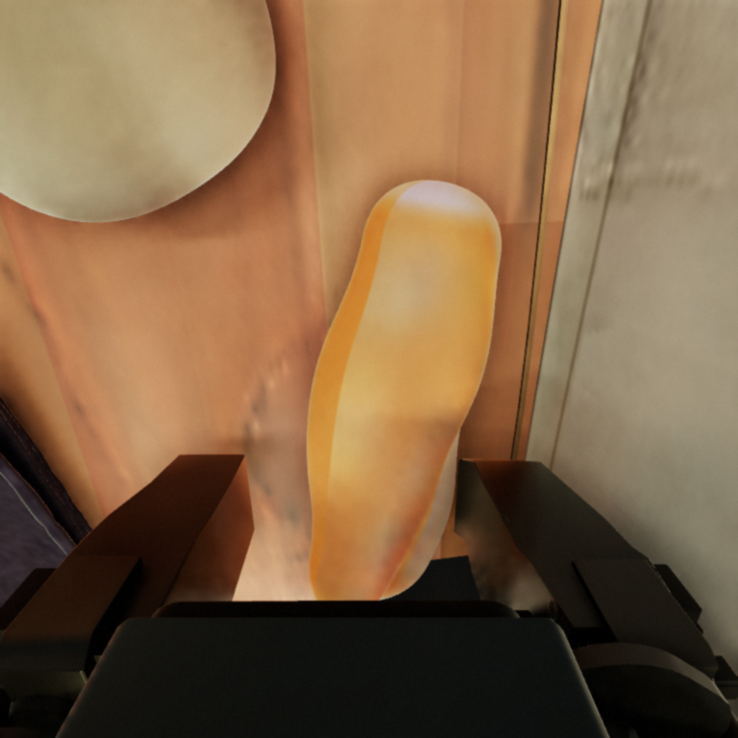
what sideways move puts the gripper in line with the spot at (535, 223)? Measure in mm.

40 to the right

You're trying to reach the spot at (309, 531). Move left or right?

left

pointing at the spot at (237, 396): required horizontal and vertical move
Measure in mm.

29 to the left, 16 up

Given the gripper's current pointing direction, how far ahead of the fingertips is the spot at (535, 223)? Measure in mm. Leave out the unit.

20

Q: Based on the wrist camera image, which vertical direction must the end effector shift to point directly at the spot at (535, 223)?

up

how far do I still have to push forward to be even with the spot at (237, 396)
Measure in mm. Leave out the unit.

9

